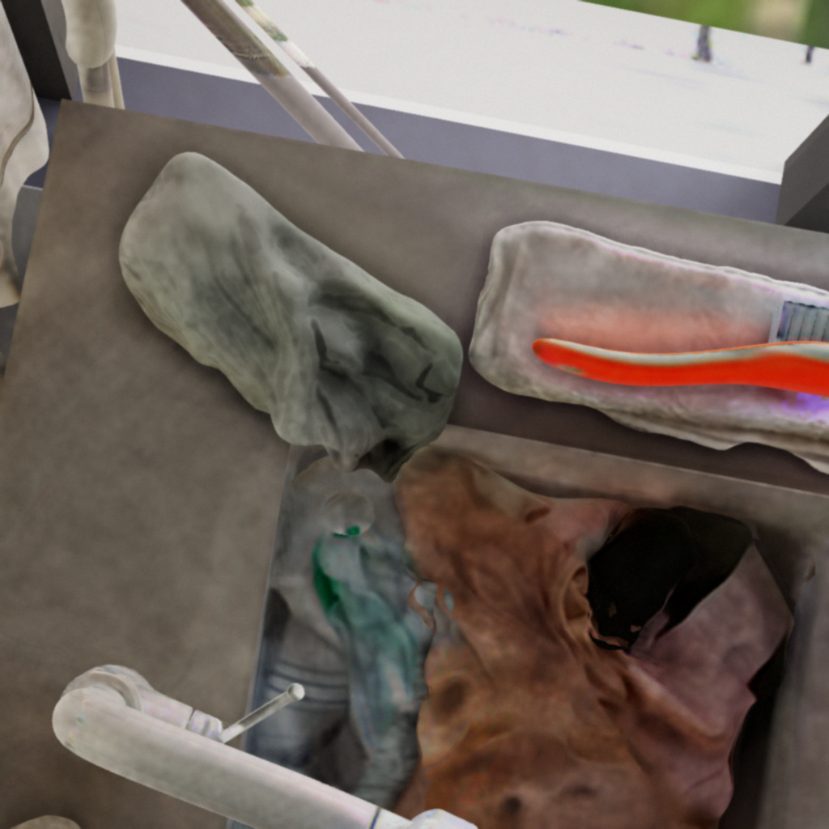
Looking at the picture, what's the actual width of the black garment near (636, 574), in meters? Roughly is fine. Answer: 0.05 meters
In this picture, how far from the camera is the white faucet near (231, 774), in meters? Roughly is fine. Answer: 0.96 meters
Whats the length of the black garment near (636, 574)
In meters, please. Roughly is fine. Answer: 0.08 meters
